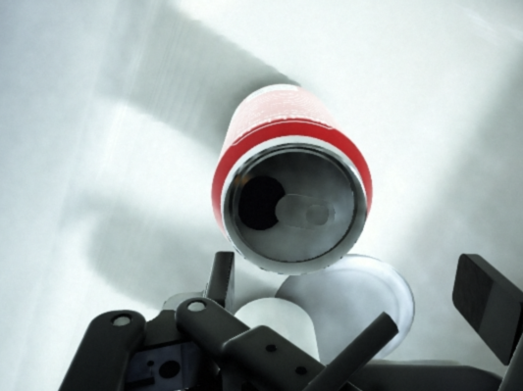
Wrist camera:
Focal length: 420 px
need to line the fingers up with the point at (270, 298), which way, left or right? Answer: Left
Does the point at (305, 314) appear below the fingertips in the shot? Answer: Yes
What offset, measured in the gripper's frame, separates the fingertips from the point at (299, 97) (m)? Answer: 0.013 meters to the left, then 0.061 meters up, then 0.055 meters forward
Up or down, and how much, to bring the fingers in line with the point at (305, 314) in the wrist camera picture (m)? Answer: 0.100 meters down
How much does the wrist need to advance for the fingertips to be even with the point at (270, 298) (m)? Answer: Approx. 0.114 meters
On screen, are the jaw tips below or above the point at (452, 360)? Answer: Above
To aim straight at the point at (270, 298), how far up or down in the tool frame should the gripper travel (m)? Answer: 0.088 meters down
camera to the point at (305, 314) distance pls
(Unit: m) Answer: Approx. 0.308 meters
